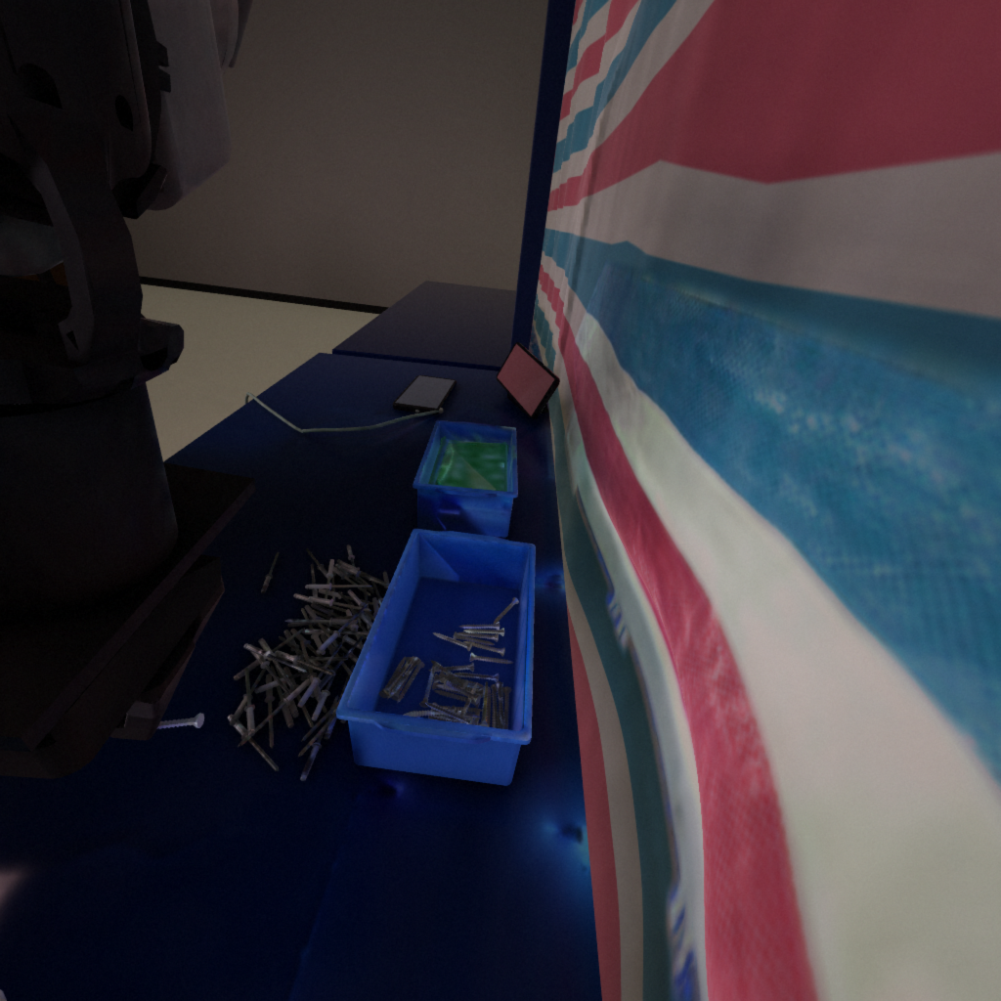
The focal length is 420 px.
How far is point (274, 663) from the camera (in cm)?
26.0
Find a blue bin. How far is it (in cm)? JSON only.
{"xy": [381, 737], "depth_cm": 20.8}
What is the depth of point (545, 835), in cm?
20.7
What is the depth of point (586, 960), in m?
0.173
